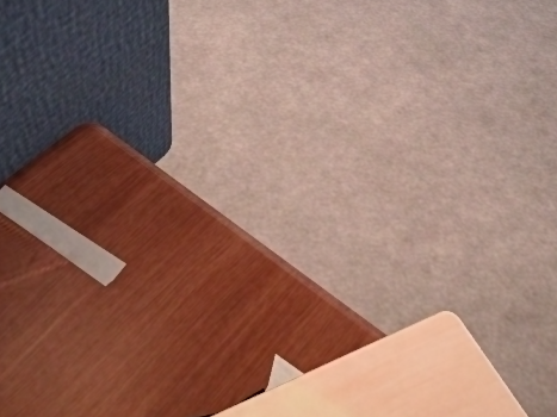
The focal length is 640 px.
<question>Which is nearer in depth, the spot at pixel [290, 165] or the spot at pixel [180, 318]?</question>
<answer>spot at pixel [180, 318]</answer>
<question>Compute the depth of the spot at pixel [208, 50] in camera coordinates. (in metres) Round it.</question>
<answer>1.4</answer>
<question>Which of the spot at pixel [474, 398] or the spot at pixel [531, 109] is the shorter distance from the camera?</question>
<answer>spot at pixel [474, 398]</answer>
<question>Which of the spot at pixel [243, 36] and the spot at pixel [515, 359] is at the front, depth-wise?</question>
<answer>spot at pixel [515, 359]</answer>
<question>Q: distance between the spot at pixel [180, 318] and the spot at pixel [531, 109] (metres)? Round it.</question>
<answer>1.2</answer>
